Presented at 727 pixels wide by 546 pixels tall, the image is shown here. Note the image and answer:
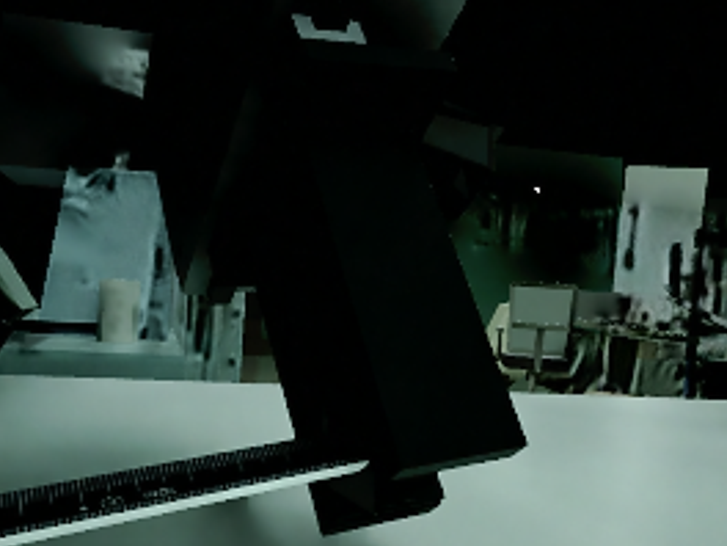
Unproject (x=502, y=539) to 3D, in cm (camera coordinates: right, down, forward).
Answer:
(3.8, 7.2, 20.4)

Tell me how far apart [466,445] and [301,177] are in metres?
0.07

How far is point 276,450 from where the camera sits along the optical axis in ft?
0.52

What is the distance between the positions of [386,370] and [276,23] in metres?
0.08

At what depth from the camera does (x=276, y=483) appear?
13.9 cm

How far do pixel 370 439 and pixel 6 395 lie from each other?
0.31 meters

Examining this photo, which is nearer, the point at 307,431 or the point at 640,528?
the point at 307,431

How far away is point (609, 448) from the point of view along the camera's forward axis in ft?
1.17

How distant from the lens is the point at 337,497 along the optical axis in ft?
0.54

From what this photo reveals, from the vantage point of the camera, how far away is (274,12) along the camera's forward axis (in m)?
0.16

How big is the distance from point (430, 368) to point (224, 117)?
8.6 cm

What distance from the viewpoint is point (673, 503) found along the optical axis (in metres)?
0.26

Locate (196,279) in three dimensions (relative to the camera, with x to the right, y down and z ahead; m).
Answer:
(-0.052, 0.002, 0.239)

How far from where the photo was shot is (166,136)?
24.9 cm

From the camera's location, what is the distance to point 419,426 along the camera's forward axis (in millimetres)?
139

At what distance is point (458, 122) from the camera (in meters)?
0.21

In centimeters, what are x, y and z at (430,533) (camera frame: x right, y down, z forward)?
(1.8, 7.1, 20.4)

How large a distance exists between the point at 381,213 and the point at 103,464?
0.15 meters

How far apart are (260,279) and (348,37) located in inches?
2.61
